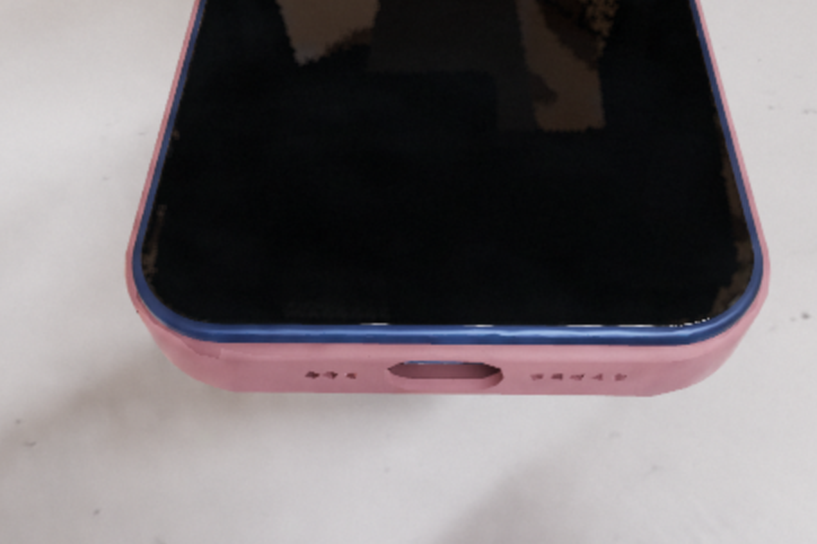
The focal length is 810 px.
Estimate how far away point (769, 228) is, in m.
0.194
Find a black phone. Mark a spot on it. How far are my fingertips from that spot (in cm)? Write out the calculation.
Where the fingertips would meet: pixel (450, 528), depth ~ 8.1 cm
Black phone: pixel (544, 76), depth ~ 10.7 cm
Ahead = object depth - fingertip depth = 10.7 - 8.1 = 2.6 cm
Right of the fingertips ~ 1.3 cm
Down from the fingertips ~ -5.1 cm
Straight-line distance = sqrt(ahead**2 + right**2 + down**2) = sqrt(2.6**2 + 1.3**2 + (-5.1)**2) = 5.9 cm
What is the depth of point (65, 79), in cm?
22.2
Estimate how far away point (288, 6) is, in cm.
11.6
